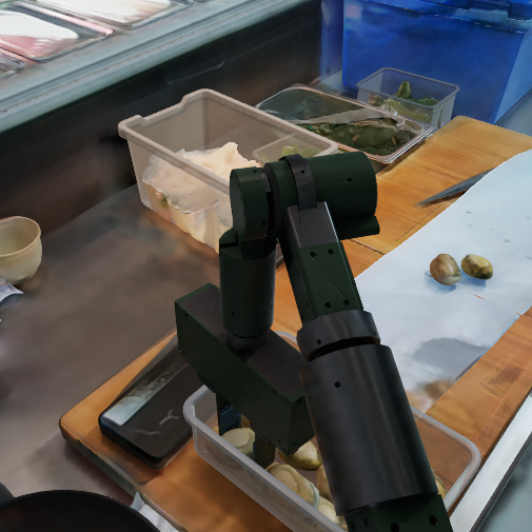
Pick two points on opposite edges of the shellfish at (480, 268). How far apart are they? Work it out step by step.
True size: about 4.2 cm
Edge pixels: (461, 261), (492, 272)
Size in pixels = sqrt((492 - 461)^2 + (272 - 261)^2) = 33 px
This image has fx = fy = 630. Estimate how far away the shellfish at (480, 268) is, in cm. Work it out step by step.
Depth = focal length * true size / size in pixels = 630 * 4.2 / 33 = 80.2 cm
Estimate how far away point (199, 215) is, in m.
0.965
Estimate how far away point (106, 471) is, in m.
0.677
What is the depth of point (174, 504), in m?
0.632
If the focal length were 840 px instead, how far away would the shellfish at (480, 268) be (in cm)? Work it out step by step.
Depth = focal length * true size / size in pixels = 840 * 4.2 / 33 = 106.9 cm
